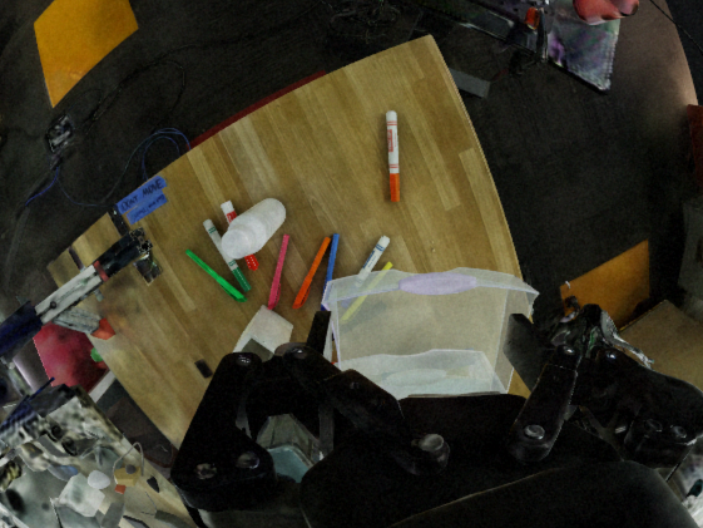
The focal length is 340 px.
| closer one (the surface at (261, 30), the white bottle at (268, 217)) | The white bottle at (268, 217). |
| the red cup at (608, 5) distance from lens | 301 millimeters. |
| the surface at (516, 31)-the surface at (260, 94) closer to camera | The surface at (516, 31). |
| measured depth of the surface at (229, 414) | 79 millimeters. |
